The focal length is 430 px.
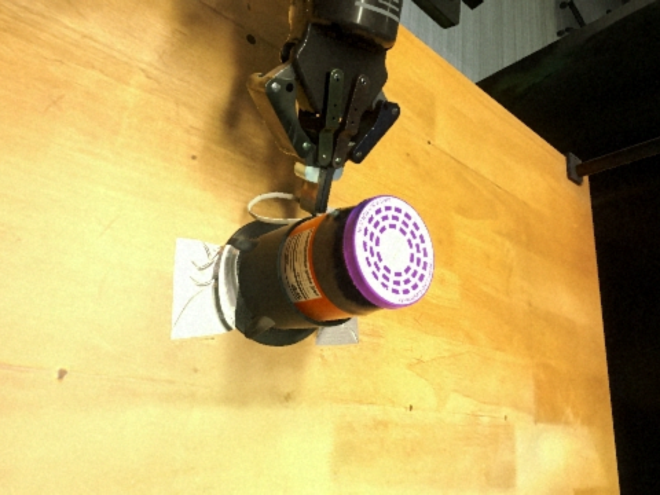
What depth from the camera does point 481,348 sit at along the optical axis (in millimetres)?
500

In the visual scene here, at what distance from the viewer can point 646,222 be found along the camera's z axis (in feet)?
2.44

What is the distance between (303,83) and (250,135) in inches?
3.74

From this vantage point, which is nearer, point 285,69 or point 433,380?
point 285,69

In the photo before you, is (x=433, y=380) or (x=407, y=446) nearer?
(x=407, y=446)

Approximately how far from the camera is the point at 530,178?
659 mm

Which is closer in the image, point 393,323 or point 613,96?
point 393,323

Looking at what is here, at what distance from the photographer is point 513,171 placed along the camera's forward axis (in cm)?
63.2

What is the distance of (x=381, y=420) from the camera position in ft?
1.28

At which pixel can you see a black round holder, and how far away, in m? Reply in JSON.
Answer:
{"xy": [217, 305], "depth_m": 0.319}

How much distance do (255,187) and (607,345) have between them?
69.9 cm

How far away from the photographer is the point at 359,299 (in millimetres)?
249

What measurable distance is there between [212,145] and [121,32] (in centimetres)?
9.9

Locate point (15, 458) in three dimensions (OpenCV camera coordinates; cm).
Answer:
(-16.7, 11.3, 23.8)

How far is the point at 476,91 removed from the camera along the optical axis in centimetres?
61.3

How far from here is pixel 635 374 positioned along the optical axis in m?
0.70

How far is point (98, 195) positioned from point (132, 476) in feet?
0.58

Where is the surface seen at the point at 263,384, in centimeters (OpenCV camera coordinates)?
(-5.0, 10.3, 33.0)
